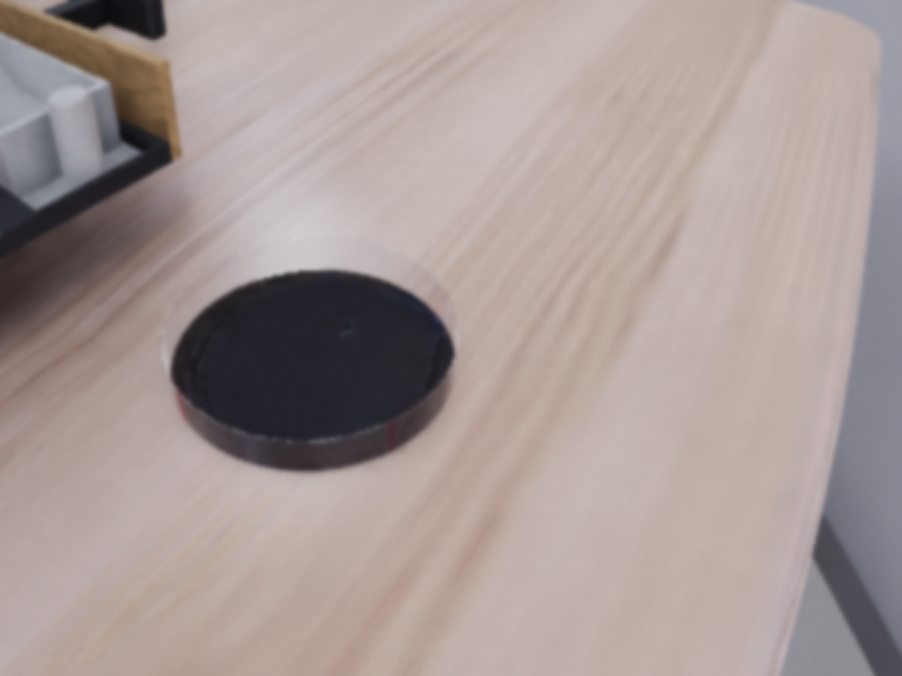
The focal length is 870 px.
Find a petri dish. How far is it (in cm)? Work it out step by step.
Position in the image: (301, 383)
Opposite edges: (161, 356), (459, 356)
Span in the image = 459 - 161 = 298 px
True span ≈ 8.9 cm
Depth = focal length · true span / span in the image = 870 · 8.9 / 298 = 26.0 cm
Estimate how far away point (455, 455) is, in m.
0.23
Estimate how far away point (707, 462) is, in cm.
22.1
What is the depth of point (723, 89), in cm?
40.3
